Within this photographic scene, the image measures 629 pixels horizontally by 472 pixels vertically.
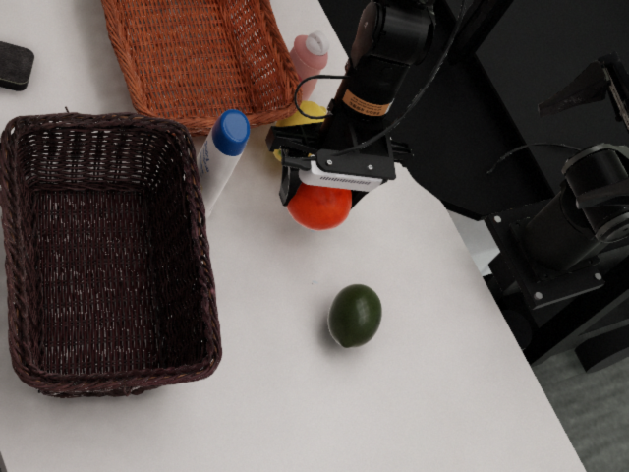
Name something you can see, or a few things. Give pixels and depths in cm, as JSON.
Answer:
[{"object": "orange brown wicker basket", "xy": [137, 97], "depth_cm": 122.2}, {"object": "dark green fruit", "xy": [360, 303], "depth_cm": 120.0}, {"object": "dark brown wicker basket", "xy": [200, 316], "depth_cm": 111.0}]

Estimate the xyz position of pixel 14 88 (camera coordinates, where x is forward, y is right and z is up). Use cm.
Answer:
(125.1, -33.7, 16.6)

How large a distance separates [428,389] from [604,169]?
0.311m

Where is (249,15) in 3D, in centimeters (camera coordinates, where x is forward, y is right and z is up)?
(136.2, -8.0, 27.0)

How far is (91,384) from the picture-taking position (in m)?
1.013

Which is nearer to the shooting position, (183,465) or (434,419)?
(183,465)

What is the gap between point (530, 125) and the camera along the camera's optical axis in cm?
147.8

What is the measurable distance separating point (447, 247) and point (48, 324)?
1.619 feet

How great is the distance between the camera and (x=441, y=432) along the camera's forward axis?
4.036 feet

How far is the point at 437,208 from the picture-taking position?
138.2 cm

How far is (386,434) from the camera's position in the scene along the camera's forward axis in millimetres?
1206

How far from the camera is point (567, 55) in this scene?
1570 mm

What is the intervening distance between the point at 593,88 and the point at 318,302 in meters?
0.380

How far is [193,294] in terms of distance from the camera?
3.663ft

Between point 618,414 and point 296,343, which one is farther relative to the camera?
point 618,414

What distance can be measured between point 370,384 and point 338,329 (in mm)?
78

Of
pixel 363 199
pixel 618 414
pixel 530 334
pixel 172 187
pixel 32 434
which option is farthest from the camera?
pixel 618 414

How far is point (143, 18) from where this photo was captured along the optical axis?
1353mm
